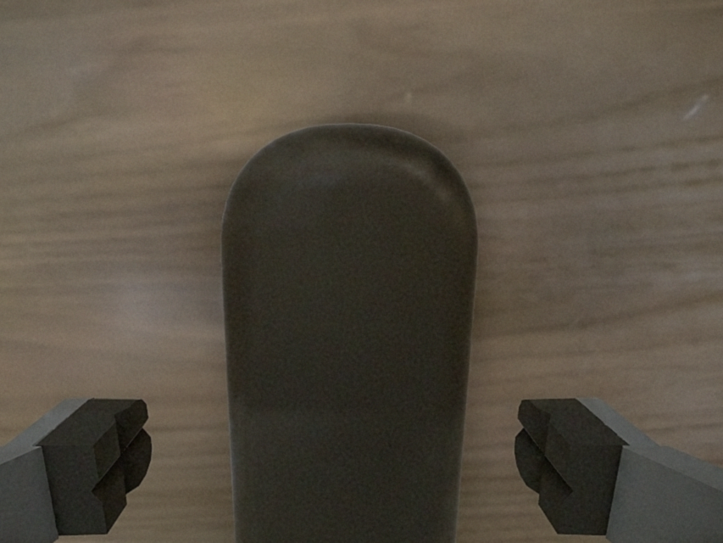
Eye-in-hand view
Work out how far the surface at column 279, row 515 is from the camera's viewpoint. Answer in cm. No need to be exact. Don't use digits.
ten centimetres

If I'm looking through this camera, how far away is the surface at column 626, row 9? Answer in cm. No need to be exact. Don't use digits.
eleven centimetres

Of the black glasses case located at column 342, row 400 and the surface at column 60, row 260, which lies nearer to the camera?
the black glasses case located at column 342, row 400

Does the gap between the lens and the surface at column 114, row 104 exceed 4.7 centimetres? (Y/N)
Y

